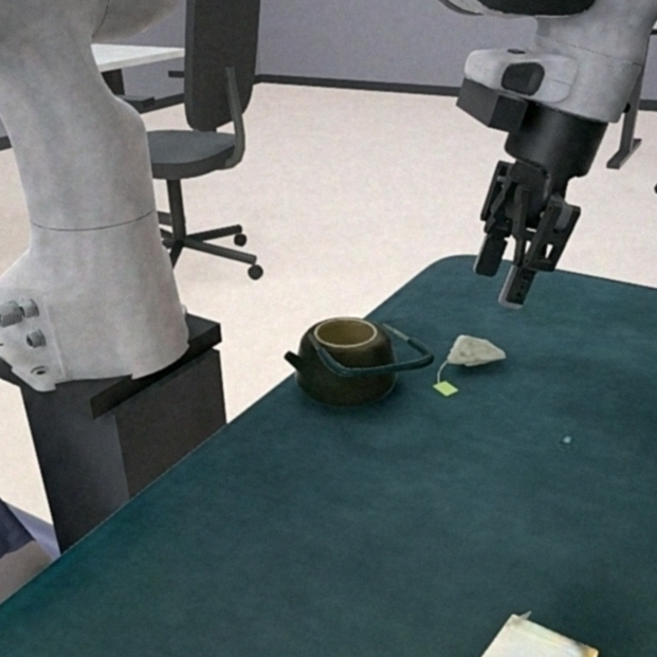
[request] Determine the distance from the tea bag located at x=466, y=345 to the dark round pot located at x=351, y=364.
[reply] About 13.2 cm.
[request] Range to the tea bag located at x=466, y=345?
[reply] About 70.4 cm.
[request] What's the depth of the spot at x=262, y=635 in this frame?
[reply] About 43.9 cm.
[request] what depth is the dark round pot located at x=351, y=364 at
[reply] About 63.2 cm.
